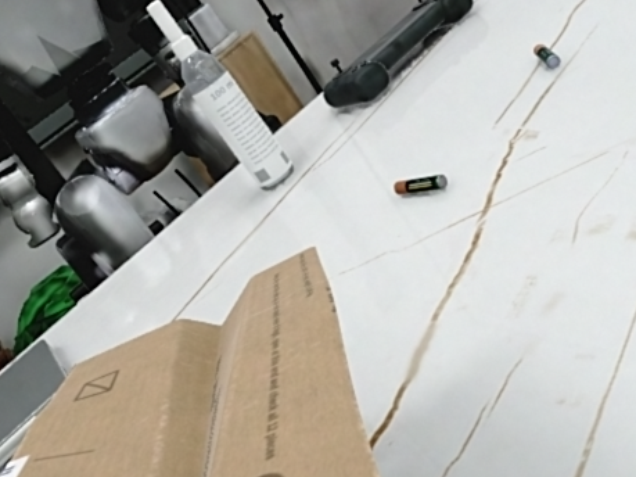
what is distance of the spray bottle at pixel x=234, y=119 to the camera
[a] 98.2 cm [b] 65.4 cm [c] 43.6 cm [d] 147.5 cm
b
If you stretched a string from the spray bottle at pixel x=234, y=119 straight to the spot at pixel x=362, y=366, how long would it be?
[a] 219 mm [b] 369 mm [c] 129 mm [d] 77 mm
b
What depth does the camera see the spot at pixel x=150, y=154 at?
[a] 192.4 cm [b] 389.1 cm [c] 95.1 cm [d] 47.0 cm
c
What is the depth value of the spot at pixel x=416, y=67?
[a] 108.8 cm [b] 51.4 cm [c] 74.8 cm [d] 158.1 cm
c
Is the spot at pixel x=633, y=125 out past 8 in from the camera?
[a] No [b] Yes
b
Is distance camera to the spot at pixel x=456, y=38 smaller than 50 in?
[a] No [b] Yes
b
